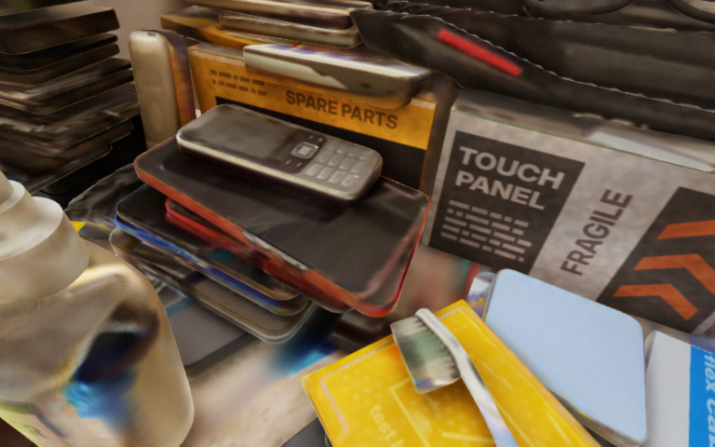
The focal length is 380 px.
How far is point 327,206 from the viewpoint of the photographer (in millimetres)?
193

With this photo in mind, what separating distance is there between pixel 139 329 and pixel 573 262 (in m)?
0.218

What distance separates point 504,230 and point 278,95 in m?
0.158

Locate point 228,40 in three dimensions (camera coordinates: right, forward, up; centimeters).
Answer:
(-8.2, 24.1, 11.6)

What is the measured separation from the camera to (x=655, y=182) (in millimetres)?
178

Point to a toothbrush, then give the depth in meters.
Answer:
(429, 336), 0.155 meters

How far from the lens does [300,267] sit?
16.6 centimetres

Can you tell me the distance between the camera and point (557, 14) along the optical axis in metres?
0.205

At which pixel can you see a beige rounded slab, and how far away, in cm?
[163, 52], 23.0 cm

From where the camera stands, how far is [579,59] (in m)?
0.203

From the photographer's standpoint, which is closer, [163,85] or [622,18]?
[622,18]

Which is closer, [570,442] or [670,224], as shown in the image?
[570,442]

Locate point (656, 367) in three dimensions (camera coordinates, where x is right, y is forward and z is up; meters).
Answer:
(0.150, 0.190, -0.072)

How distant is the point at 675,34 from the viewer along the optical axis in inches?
7.29

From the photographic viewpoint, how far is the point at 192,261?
7.58 inches

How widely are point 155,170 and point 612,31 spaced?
9.72 inches

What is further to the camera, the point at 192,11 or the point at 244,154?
the point at 192,11

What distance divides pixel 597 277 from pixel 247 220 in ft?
0.650

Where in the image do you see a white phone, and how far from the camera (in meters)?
(375, 78), 0.188 meters

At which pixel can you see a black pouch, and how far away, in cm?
(548, 89), 20.4 cm

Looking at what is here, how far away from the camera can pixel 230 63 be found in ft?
0.759
